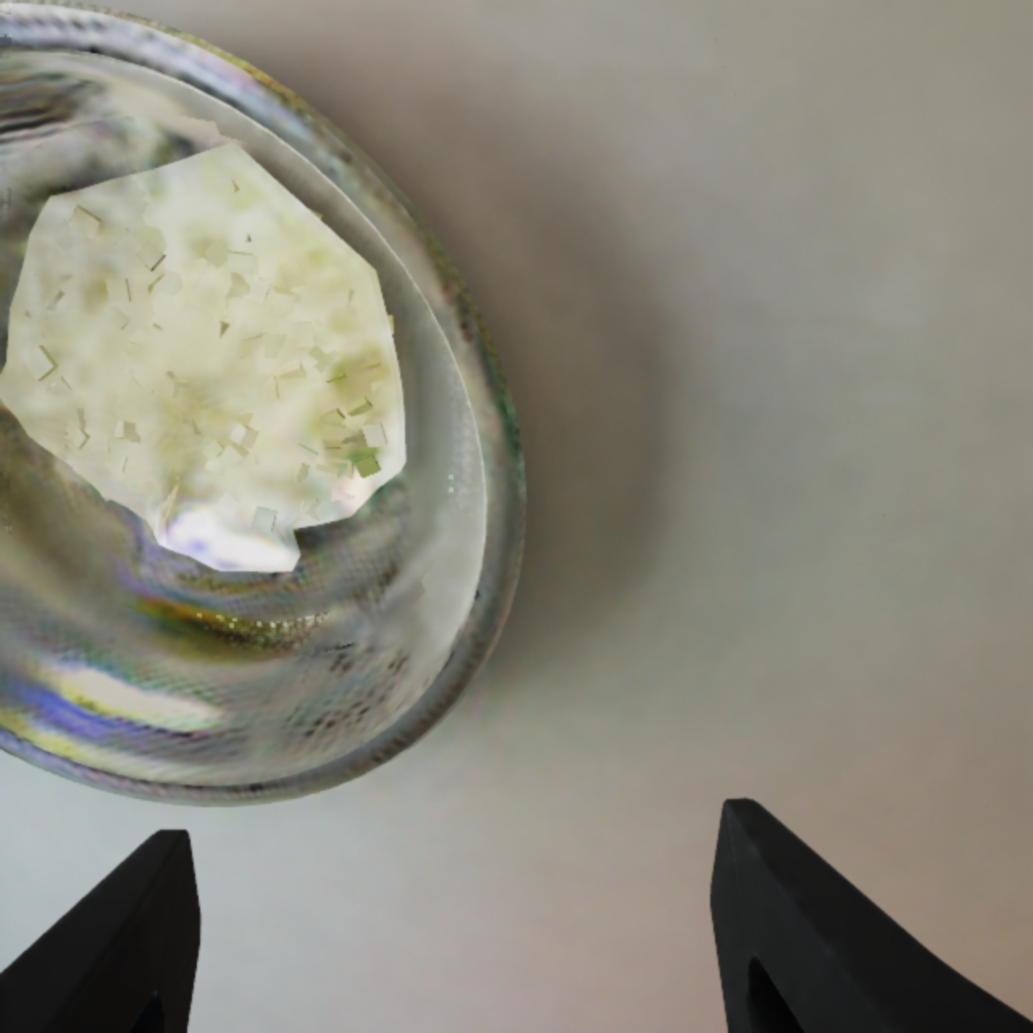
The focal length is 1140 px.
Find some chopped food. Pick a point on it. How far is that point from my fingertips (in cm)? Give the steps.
Where the fingertips would meet: at (457, 860), depth ≈ 11.4 cm
Chopped food: at (223, 380), depth ≈ 20.0 cm
Ahead = object depth - fingertip depth = 20.0 - 11.4 = 8.6 cm
Right of the fingertips ≈ -4.5 cm
Down from the fingertips ≈ -5.8 cm
Straight-line distance = √(ahead² + right² + down²) = √(8.6² + (-4.5)² + (-5.8)²) = 11.3 cm
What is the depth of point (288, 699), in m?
0.225
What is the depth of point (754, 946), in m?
0.100
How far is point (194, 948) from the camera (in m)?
0.113
